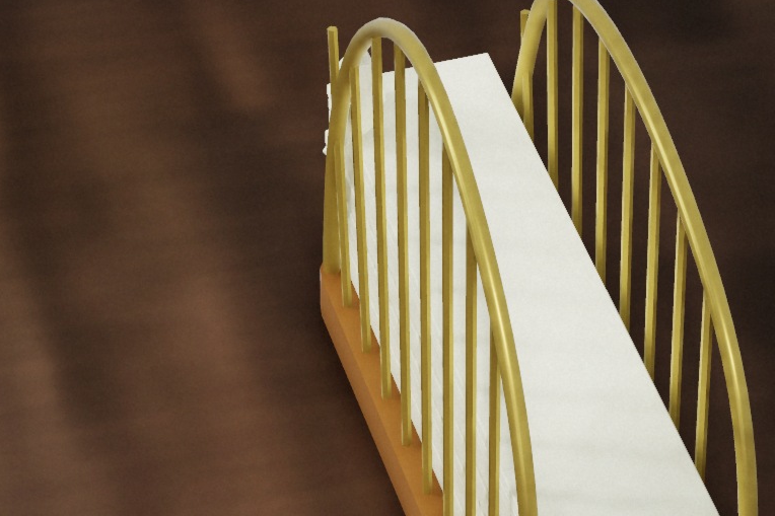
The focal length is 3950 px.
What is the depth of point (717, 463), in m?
0.816
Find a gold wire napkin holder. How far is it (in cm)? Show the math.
Location: (358, 346)
Edge pixels: (357, 32), (453, 497)
Span in the image = sqrt((453 - 357)^2 + (497 - 32)^2) = 475 px
True span ≈ 9.3 cm
Distance = focal length * true span / span in the image = 3950 * 9.3 / 475 = 77.3 cm
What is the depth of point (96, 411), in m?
0.830
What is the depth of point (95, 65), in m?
0.912
